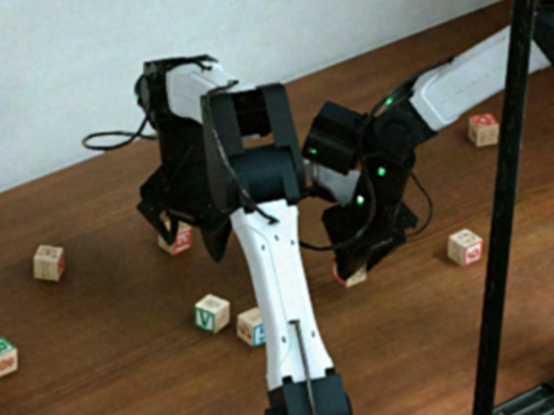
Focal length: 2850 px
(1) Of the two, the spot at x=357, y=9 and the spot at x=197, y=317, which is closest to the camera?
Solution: the spot at x=197, y=317
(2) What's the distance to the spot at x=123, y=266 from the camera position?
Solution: approx. 11.5 feet
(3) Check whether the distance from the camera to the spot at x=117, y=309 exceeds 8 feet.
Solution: yes
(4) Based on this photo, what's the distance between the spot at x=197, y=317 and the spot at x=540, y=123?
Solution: approx. 2.2 feet
